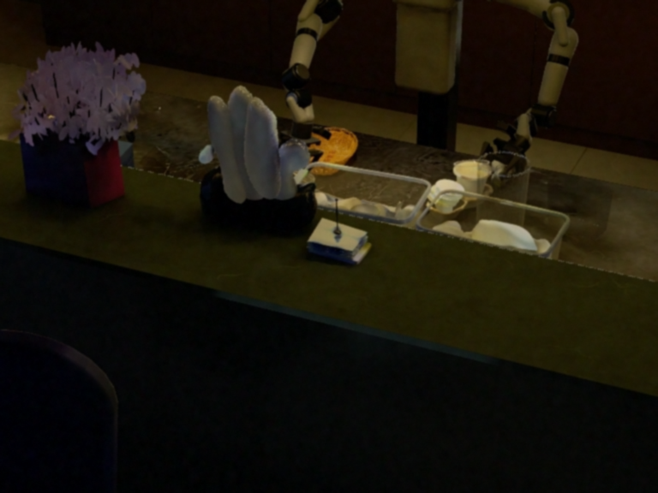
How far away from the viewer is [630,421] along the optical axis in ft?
10.94

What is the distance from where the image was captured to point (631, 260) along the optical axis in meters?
3.91

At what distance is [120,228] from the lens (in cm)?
369.6

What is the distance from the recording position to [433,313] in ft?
11.07

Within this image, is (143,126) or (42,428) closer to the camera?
(42,428)

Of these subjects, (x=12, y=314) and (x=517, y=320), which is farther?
(x=12, y=314)

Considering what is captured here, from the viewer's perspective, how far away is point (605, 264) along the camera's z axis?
389.3 centimetres

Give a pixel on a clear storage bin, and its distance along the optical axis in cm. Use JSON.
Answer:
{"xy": [540, 225], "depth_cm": 380.8}

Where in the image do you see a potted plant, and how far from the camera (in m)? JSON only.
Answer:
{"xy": [48, 145], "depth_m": 3.732}

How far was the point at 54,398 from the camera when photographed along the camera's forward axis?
340.8 cm

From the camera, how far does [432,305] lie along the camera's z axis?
11.172 ft

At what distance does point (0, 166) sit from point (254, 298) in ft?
3.08

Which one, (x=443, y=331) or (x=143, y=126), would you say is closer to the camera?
(x=443, y=331)

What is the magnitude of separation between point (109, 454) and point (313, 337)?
0.55 meters

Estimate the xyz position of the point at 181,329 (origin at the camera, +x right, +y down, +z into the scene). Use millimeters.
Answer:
(-365, 206, 3747)

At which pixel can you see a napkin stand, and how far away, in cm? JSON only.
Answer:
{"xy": [332, 234], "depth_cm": 359.1}

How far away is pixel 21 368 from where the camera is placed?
3.38 meters

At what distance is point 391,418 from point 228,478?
55.5 cm

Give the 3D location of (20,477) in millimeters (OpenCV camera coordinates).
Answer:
(-719, 539, 3543)

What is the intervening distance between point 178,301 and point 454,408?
726 millimetres
